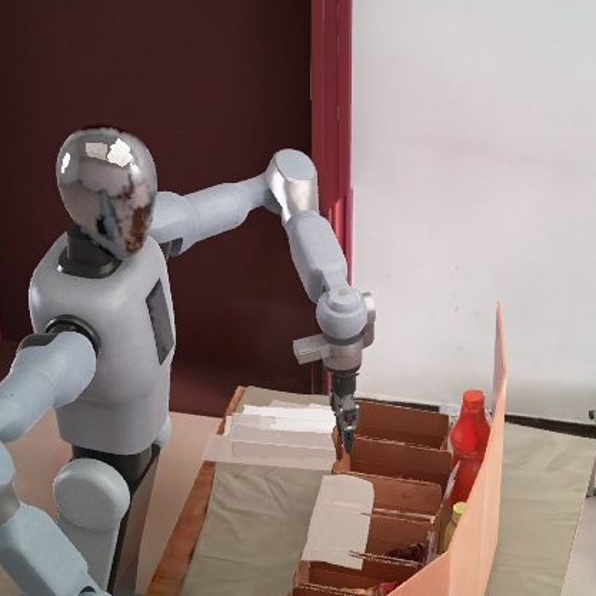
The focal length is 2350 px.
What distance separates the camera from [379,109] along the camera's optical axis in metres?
5.326

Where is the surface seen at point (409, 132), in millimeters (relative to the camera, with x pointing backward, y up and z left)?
(-5343, 377, -254)

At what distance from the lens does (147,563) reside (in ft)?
17.813

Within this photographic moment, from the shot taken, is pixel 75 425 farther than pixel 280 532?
No

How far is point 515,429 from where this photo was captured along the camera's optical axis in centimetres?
503.3

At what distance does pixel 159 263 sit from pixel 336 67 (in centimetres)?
122.4

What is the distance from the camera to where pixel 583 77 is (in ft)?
16.932

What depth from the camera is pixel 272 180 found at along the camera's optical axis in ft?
14.822

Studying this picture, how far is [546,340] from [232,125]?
909 mm

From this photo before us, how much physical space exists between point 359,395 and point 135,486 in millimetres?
1503

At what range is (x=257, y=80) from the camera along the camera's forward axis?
18.077 feet

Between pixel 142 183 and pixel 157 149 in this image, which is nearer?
pixel 142 183

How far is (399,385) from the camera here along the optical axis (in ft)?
18.913

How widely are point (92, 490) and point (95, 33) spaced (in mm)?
1587

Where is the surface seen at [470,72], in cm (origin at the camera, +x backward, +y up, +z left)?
(-521.7, 50.2, -38.5)

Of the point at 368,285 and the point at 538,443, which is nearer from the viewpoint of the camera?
the point at 538,443

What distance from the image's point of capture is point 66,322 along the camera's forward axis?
405.9 centimetres
